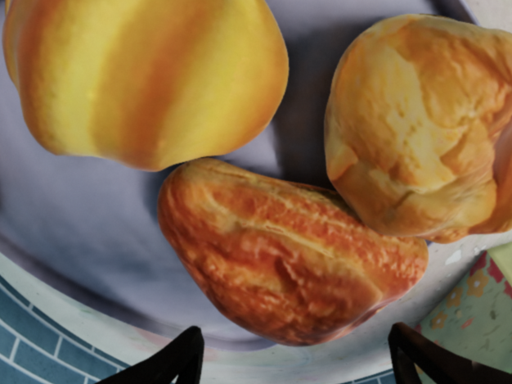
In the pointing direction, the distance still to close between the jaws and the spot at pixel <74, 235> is 1.4 cm.
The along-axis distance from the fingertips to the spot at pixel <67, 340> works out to 7.2 cm.
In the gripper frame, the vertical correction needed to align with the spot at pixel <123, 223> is 5.2 cm up.
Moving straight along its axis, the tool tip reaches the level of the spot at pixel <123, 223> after 1.5 cm.
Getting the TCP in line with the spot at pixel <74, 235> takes 12.7 cm left and 4.0 cm up.
